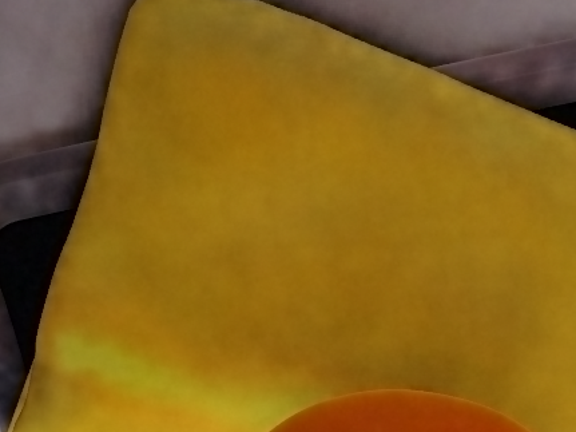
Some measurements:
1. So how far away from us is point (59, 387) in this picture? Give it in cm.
approximately 15.2 cm
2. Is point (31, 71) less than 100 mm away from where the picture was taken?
no
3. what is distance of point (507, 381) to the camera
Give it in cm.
approximately 14.7 cm
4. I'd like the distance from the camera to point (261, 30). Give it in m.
approximately 0.139 m
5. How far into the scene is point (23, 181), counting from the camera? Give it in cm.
approximately 15.1 cm
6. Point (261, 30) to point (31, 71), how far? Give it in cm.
approximately 3.5 cm
